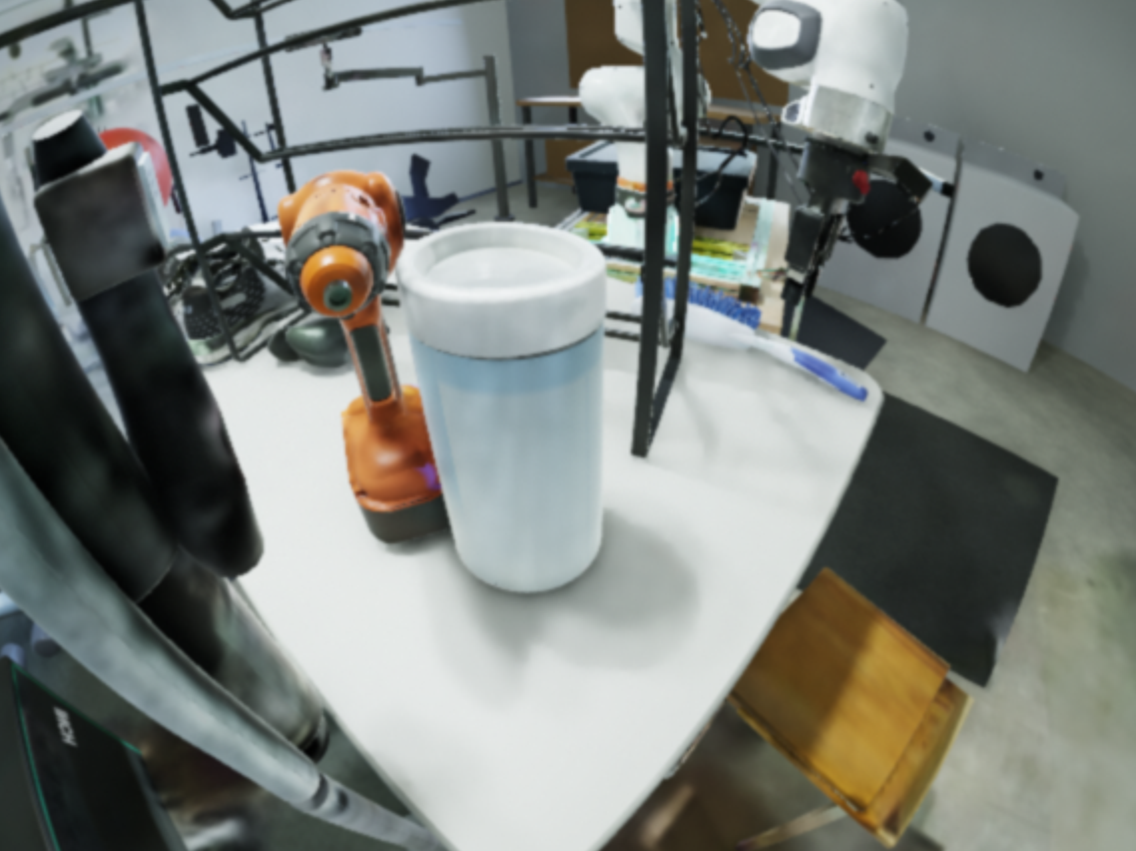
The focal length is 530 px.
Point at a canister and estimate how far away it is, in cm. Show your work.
Position in the image: (550, 500)
Edge pixels: (435, 463), (602, 453)
Apparent size = √((602 − 435)² + (463 − 453)²) = 167 px
Real size ≈ 9.8 cm
Depth = focal length × real size / apparent size = 530 × 9.8 / 167 = 31.1 cm
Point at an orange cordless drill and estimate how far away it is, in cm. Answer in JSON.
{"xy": [392, 476], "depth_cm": 35.7}
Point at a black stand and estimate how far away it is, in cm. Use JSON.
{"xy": [657, 50], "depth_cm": 24.0}
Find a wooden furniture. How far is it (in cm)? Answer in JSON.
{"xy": [875, 710], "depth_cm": 48.4}
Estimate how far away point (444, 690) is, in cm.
29.2
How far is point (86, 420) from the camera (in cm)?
12.0
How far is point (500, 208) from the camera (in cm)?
149.3
